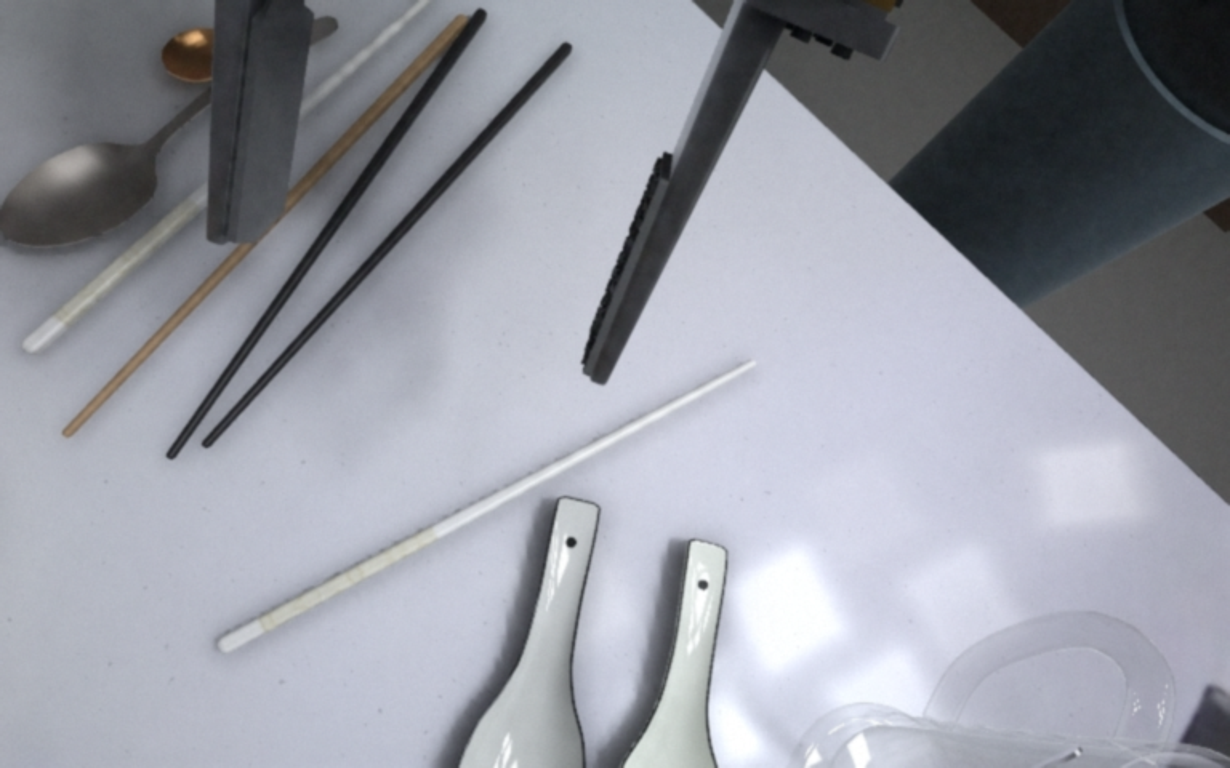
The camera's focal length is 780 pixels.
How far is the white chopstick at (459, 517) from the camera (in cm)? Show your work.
Actual span ≈ 22.6 cm
Edge pixels: (217, 648), (754, 360)
Span in the image = √((754 - 217)² + (648 - 360)²) = 609 px
Depth = focal length · actual span / span in the image = 780 · 22.6 / 609 = 28.9 cm
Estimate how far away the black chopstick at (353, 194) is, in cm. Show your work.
Actual span ≈ 23.3 cm
Edge pixels: (168, 459), (484, 9)
Span in the image = √((484 - 168)² + (459 - 9)²) = 550 px
Depth = focal length · actual span / span in the image = 780 · 23.3 / 550 = 33.0 cm
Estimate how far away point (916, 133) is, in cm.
149.2
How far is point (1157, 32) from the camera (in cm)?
46.5
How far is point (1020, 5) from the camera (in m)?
1.572
